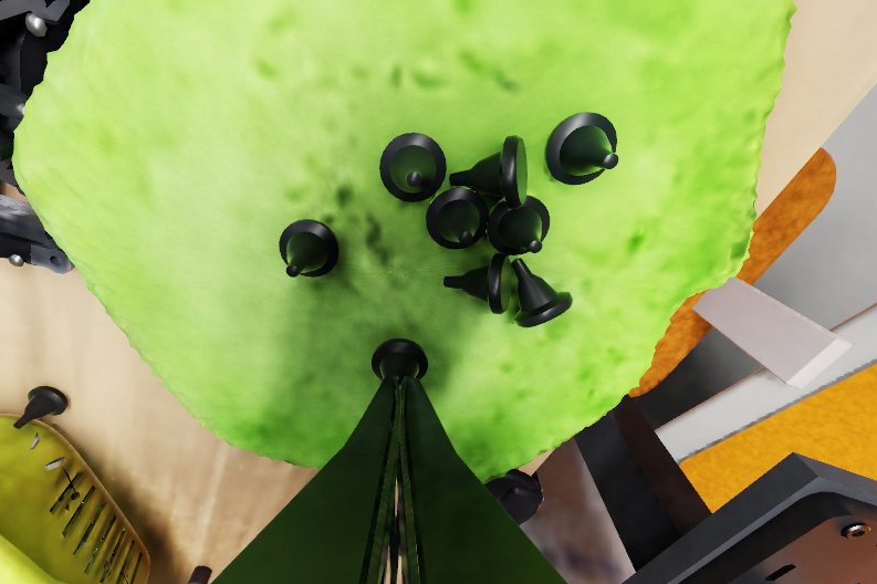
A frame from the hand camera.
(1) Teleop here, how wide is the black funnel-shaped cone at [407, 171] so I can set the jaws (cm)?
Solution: Around 1.6 centimeters, I'd say.
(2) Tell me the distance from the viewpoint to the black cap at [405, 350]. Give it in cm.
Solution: Somewhere near 10.0 centimeters.
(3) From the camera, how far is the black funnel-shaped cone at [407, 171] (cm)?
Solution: 7.7 centimeters from the camera.
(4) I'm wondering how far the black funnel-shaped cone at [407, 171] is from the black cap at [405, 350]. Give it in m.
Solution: About 0.047 meters apart.
